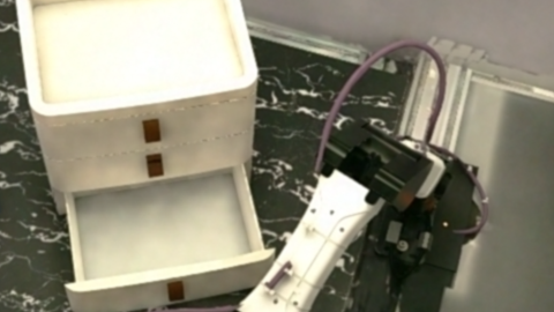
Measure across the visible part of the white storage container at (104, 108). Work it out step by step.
Physical size: about 26.5 cm
Edge pixels: (41, 148), (253, 120)
Apparent size = sqrt((253 - 41)^2 + (148 - 120)^2) = 214 px
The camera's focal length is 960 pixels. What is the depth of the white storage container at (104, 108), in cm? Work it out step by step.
Depth = focal length * physical size / apparent size = 960 * 26.5 / 214 = 118.9 cm
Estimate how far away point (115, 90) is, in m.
1.157
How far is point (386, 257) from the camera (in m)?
1.328
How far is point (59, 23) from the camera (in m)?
1.207
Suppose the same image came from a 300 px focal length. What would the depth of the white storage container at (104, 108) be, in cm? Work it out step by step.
Depth = focal length * physical size / apparent size = 300 * 26.5 / 214 = 37.1 cm
